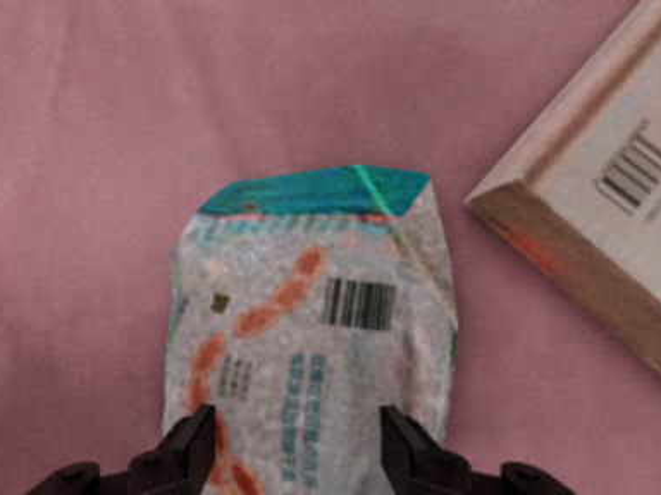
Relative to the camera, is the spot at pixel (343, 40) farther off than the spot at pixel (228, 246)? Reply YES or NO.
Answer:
YES
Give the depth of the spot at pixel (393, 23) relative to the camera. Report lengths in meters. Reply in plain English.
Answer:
The spot at pixel (393, 23) is at a depth of 0.170m.
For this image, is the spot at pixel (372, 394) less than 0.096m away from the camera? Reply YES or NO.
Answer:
NO
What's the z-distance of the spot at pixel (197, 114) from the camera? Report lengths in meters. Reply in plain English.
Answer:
Looking through the camera, the spot at pixel (197, 114) is about 0.153m away.
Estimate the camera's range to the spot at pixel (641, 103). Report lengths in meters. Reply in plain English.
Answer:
The picture puts the spot at pixel (641, 103) at a depth of 0.137m.
